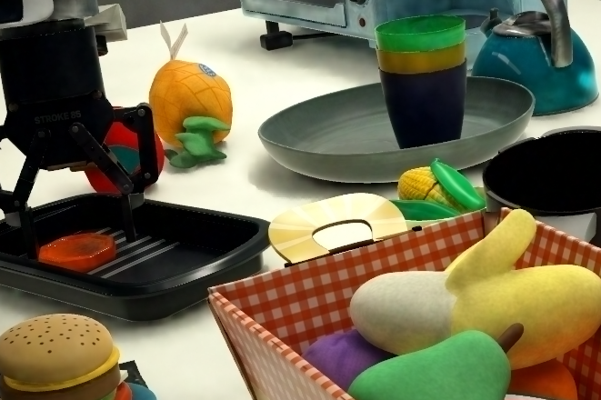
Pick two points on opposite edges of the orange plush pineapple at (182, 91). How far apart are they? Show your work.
Real size ≈ 7.8 cm
Edge pixels: (149, 99), (226, 82)
Size in the image = √((226 - 149)² + (99 - 82)²) = 79 px
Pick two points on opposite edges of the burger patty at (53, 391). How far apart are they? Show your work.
Real size ≈ 6.6 cm
Edge pixels: (0, 397), (119, 384)
Size in the image = √((119 - 0)² + (397 - 384)²) = 120 px
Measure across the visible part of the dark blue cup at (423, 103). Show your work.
Real size ≈ 6.8 cm
Edge pixels: (386, 108), (465, 99)
Size in the image = √((465 - 386)² + (108 - 99)²) = 80 px
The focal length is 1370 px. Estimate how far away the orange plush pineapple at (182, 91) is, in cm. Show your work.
Distance = focal length × real size / size in the image = 1370 × 7.8 / 79 = 135.3 cm
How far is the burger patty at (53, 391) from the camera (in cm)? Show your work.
Distance = focal length × real size / size in the image = 1370 × 6.6 / 120 = 75.3 cm
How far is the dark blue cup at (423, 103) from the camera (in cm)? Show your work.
Distance = focal length × real size / size in the image = 1370 × 6.8 / 80 = 116.5 cm
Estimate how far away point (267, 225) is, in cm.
100.2
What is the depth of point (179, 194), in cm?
121.3
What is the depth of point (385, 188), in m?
1.15
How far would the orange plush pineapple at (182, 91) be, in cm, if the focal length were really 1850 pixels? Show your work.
Distance = focal length × real size / size in the image = 1850 × 7.8 / 79 = 182.7 cm
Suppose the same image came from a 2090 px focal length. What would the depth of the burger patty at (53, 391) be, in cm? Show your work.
Distance = focal length × real size / size in the image = 2090 × 6.6 / 120 = 115.0 cm
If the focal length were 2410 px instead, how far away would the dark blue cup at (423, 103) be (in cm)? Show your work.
Distance = focal length × real size / size in the image = 2410 × 6.8 / 80 = 204.8 cm
